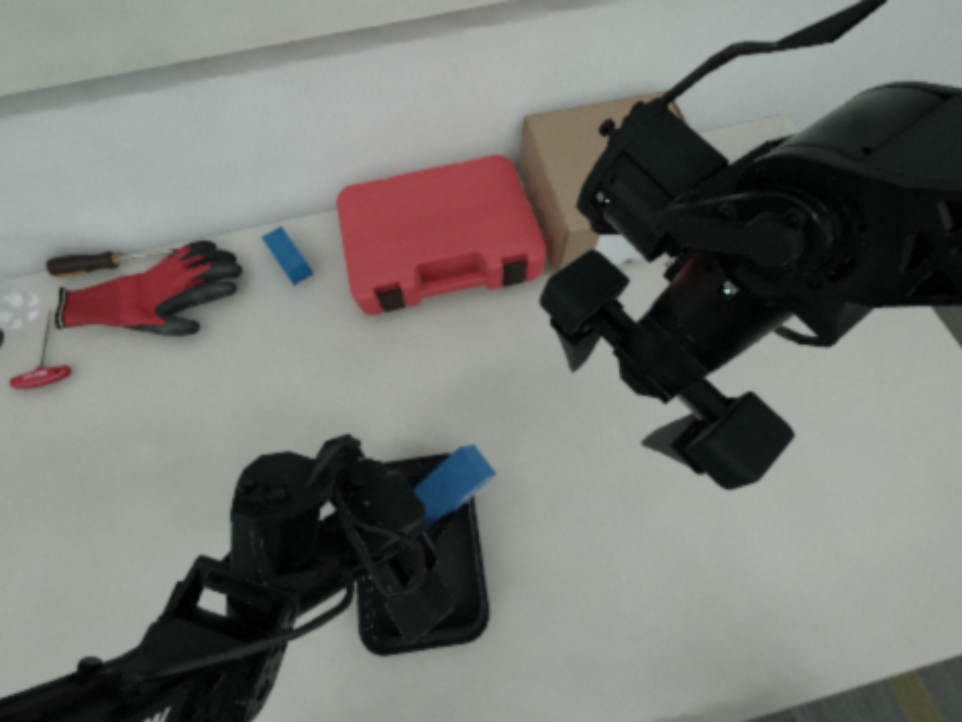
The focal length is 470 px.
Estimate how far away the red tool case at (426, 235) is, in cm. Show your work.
Real size ~ 28.2 cm
Edges: (344, 253), (533, 213)
Apparent size = sqrt((533 - 344)**2 + (253 - 213)**2) = 193 px
Distance = focal length * real size / apparent size = 470 * 28.2 / 193 = 68.7 cm
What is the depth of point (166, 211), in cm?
71.7
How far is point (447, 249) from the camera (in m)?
0.67
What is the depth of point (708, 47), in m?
0.70
